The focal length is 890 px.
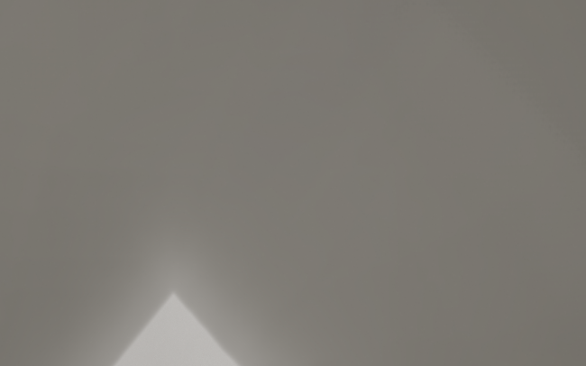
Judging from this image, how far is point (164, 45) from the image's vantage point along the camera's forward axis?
0.163m

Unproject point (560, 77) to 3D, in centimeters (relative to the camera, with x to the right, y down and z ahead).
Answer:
(4.8, -1.9, 16.1)

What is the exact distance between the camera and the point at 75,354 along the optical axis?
0.145 metres

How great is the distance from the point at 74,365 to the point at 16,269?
0.064 feet

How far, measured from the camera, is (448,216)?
0.499 ft

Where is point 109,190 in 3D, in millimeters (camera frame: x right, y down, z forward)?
(-32, 1, 154)

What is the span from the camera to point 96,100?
0.160m

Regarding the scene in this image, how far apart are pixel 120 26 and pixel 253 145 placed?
3.4 cm

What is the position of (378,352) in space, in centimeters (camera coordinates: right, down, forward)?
(1.4, 2.8, 14.5)

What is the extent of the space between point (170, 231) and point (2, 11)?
54 millimetres

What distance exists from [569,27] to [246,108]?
0.061 m

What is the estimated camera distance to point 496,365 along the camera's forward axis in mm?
144

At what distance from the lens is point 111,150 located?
0.157 meters

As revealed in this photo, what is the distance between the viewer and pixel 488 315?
0.147 m

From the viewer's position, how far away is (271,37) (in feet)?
0.534

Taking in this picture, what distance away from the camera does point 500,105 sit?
0.159 m

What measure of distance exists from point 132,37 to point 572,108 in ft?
0.265
